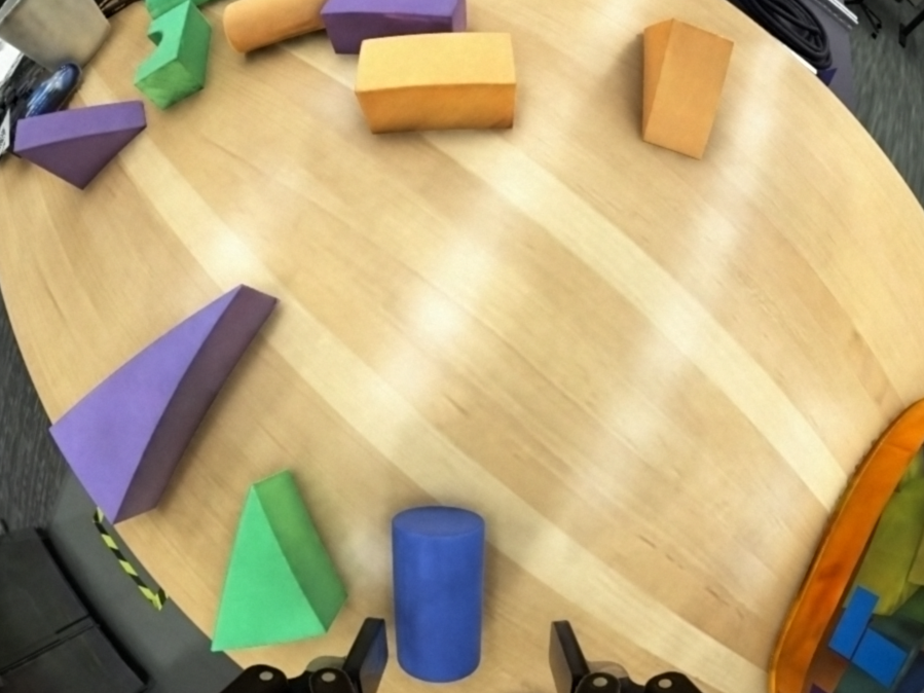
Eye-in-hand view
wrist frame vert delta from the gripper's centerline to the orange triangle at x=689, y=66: 26 cm up
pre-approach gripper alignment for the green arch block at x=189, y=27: 20 cm left, then 34 cm up
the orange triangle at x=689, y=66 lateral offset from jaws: 12 cm right
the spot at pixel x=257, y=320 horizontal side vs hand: left
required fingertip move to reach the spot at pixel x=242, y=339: 11 cm left, then 12 cm up, then 3 cm forward
